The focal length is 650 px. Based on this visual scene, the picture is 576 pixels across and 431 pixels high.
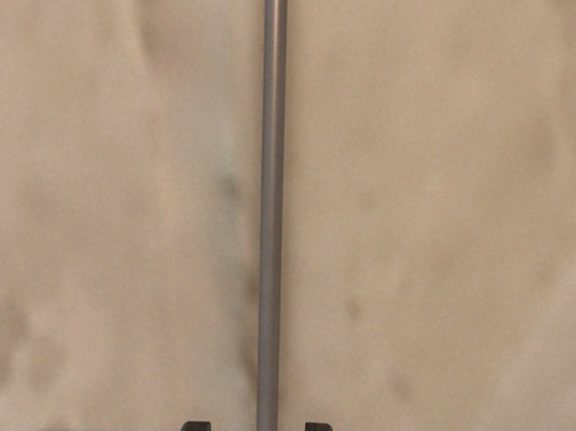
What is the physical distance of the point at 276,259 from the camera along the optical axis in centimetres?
18.2

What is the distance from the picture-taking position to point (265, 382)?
185 millimetres

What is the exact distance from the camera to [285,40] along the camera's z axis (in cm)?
17.7

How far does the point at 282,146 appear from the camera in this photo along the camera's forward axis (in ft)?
0.591

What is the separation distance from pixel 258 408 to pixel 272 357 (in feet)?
0.053

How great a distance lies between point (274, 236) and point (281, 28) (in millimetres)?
57

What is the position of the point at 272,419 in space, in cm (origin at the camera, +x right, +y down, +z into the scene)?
(-0.4, 5.9, 18.7)

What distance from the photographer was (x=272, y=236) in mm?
181

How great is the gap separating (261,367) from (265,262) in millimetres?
31

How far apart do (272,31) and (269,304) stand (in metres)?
0.075

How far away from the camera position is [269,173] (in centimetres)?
17.9

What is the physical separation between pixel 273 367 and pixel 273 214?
0.145ft

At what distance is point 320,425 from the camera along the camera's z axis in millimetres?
154

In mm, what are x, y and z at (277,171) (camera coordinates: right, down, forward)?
(-3, -12, 179)

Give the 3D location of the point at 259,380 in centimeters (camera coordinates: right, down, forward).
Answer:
(-0.8, 4.8, 18.6)

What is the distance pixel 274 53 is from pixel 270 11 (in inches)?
0.44

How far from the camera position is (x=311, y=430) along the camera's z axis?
0.494ft

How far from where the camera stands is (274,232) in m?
0.181
